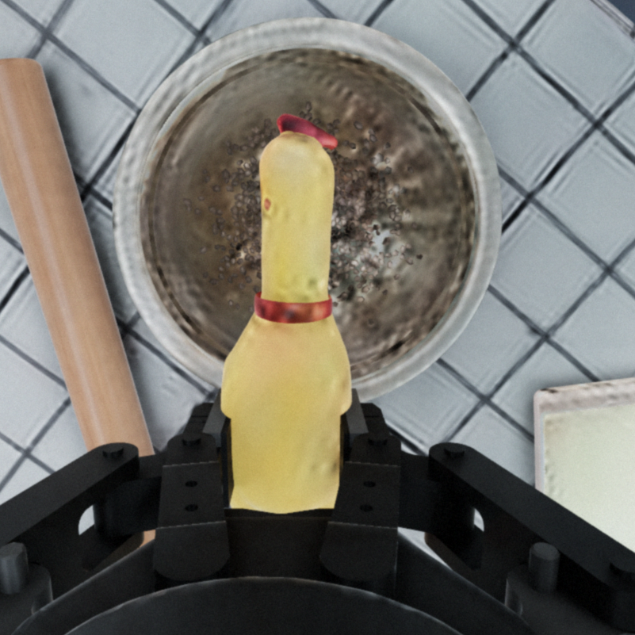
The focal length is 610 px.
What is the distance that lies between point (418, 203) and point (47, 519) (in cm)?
17.1

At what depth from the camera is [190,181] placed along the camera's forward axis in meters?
0.228

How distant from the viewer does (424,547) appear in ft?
0.952

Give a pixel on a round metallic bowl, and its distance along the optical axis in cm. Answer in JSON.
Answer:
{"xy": [453, 217], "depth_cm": 22.4}

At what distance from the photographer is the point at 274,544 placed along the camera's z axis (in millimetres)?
113

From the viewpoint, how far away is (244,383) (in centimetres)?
16.7

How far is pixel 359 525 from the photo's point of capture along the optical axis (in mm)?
105

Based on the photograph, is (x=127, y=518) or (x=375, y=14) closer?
(x=127, y=518)

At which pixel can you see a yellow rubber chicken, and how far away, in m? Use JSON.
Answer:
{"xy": [277, 472], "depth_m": 0.166}

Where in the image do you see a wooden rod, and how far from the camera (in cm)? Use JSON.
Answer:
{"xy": [70, 247], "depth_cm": 22.8}

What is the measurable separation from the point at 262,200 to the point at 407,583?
10.8 centimetres

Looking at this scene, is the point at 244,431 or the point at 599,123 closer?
the point at 244,431

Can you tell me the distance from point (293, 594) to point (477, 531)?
0.330 ft

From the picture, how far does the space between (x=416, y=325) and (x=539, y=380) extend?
7.9 cm

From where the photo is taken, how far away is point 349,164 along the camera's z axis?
23.8 cm

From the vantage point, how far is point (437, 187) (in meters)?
0.227

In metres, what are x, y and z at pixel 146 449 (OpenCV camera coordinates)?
(-0.073, 0.056, 0.255)

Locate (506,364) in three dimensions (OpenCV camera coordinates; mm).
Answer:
(83, 21, 270)

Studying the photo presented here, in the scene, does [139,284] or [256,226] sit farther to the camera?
[256,226]

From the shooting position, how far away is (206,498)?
0.384 feet
